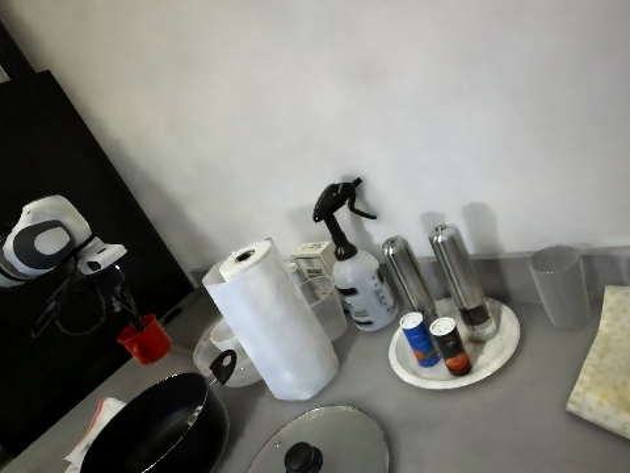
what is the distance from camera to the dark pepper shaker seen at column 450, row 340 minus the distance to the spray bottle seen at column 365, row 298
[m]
-0.205
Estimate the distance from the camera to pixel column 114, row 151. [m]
1.345
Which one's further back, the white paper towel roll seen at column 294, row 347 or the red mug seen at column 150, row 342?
red mug
